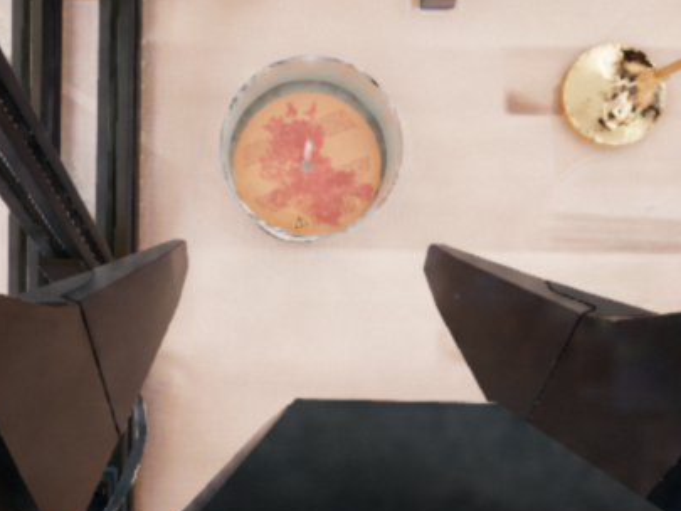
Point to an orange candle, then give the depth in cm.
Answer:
[273,84], 14.4 cm

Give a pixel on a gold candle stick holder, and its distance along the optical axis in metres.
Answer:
(611, 93), 0.244 metres

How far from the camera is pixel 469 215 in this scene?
0.803 feet

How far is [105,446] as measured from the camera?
62mm

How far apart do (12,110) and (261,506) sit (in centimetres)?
15.9

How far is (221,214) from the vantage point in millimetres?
210

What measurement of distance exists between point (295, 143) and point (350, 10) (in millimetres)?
140

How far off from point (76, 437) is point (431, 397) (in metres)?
0.225

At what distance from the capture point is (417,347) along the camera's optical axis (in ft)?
0.788

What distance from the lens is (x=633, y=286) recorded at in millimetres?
268

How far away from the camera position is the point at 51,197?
115 millimetres

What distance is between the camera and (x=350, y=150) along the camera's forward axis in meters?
0.155

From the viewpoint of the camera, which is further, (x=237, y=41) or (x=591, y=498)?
(x=237, y=41)

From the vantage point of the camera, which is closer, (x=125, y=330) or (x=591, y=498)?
(x=591, y=498)

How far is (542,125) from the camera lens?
25.3 centimetres

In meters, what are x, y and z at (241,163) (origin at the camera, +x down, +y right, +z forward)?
(-0.043, -0.049, 0.144)

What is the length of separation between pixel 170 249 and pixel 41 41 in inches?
8.17

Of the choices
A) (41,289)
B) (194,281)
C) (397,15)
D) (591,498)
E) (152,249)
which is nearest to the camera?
(591,498)

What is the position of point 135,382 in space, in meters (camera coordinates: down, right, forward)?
(0.031, -0.051, 0.071)
